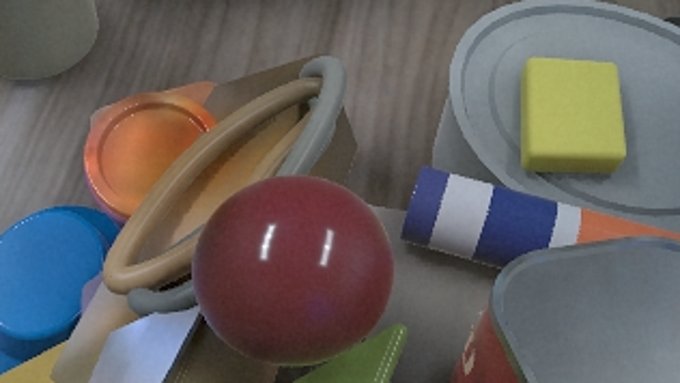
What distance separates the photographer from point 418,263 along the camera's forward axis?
27.8 centimetres

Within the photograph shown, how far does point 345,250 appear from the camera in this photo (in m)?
0.213

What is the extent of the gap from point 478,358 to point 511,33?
0.530 feet

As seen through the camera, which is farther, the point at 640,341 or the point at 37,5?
the point at 37,5

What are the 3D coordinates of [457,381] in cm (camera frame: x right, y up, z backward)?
(3.4, -5.6, -24.6)

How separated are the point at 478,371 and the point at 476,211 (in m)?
0.057

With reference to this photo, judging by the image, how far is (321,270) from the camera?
20.9 centimetres

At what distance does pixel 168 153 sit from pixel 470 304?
12.2 cm

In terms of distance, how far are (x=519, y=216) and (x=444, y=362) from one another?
51 mm

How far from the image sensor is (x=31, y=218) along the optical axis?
29.2 centimetres

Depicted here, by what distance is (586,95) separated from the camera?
305 millimetres

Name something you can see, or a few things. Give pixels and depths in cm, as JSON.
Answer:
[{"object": "yellow block", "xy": [564, 125], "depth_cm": 29.6}, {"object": "red tin", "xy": [588, 321], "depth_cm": 20.5}]

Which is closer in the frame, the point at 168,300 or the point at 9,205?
the point at 168,300

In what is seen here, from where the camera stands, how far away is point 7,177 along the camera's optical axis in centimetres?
34.4

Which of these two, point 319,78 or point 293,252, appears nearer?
point 293,252

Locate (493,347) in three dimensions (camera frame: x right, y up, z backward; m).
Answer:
(0.038, -0.039, -0.211)

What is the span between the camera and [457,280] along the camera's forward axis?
0.905 feet

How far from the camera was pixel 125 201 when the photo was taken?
28.8 centimetres
